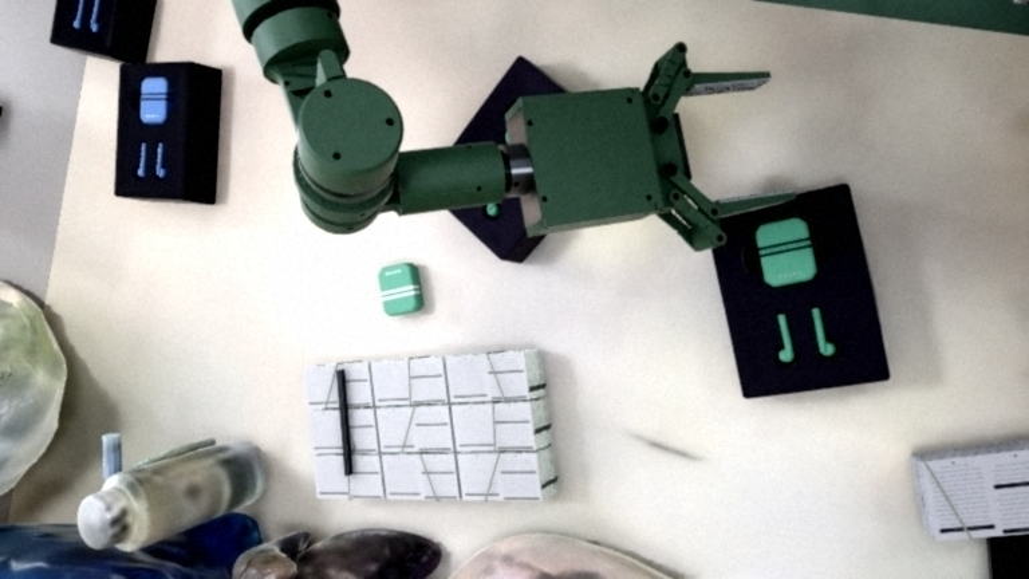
Q: The green charging case @ (393, 278) — how wide is it in reality? [centimetres]
A: The true width of the green charging case @ (393, 278) is 4.6 centimeters.
Q: Not the pixel distance, the real one: how far is the bottle @ (180, 485) from the green charging case @ (393, 278)? [centimetres]
A: A string stretched from the bottle @ (180, 485) to the green charging case @ (393, 278) would measure 31.0 centimeters.
